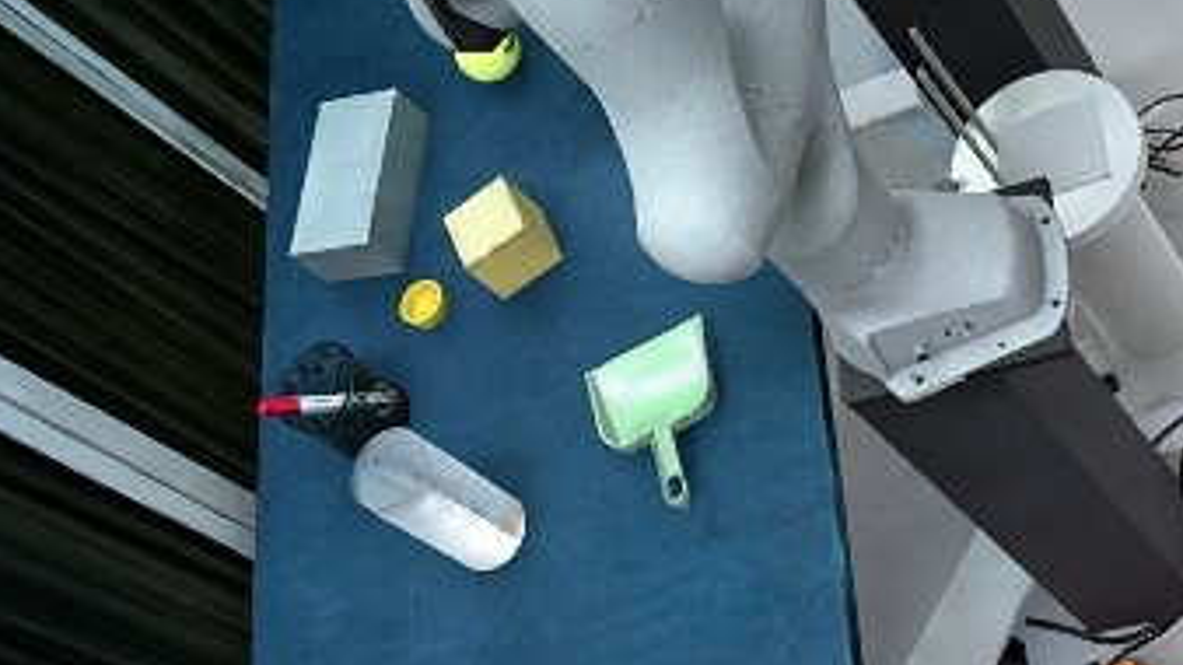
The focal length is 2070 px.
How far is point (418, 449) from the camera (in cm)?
182.6
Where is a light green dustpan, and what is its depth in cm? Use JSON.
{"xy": [663, 376], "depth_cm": 189.4}
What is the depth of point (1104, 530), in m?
2.106
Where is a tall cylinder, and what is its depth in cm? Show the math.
Location: (390, 467)
Edges: (416, 537), (461, 462)
Size in pixels = sqrt((461 - 416)^2 + (537 - 462)^2) = 87 px
True size ≈ 7.5 cm
Distance = focal length * true size / size in pixels = 2070 * 7.5 / 87 = 178.4 cm
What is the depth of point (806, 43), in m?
1.528
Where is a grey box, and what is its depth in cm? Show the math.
Location: (341, 183)
Edges: (344, 279), (377, 91)
Size in pixels = sqrt((377 - 344)^2 + (279 - 91)^2) = 191 px
True size ≈ 19.6 cm
Distance = focal length * true size / size in pixels = 2070 * 19.6 / 191 = 212.4 cm
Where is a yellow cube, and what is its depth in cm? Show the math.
Location: (516, 236)
Edges: (473, 196), (531, 279)
Size in pixels = sqrt((531 - 473)^2 + (279 - 196)^2) = 101 px
True size ≈ 9.7 cm
Distance = focal length * true size / size in pixels = 2070 * 9.7 / 101 = 198.8 cm
